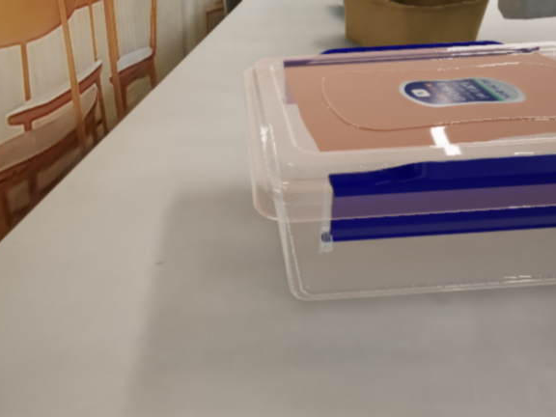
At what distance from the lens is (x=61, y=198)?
0.28 metres

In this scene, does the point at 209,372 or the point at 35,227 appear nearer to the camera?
the point at 209,372

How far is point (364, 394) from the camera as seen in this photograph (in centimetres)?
16.5

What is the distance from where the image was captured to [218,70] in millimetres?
488

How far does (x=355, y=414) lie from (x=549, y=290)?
114 millimetres

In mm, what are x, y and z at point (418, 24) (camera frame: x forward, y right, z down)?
(470, 144, -190)

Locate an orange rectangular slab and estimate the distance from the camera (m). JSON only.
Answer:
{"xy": [305, 136], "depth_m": 0.176}

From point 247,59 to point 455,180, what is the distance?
418 millimetres

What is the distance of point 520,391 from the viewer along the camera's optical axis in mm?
167

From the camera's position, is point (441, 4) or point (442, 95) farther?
point (441, 4)

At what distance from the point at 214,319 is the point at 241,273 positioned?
1.21 inches

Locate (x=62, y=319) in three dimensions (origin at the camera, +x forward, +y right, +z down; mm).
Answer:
(193, -96, 49)

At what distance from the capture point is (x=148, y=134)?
0.35m

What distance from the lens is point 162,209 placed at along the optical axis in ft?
0.87

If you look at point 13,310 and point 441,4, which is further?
point 441,4

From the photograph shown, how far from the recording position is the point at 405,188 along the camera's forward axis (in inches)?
5.91

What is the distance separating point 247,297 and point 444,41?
40.7cm

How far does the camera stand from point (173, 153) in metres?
0.33

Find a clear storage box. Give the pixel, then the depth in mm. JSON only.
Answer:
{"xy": [346, 266], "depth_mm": 186}
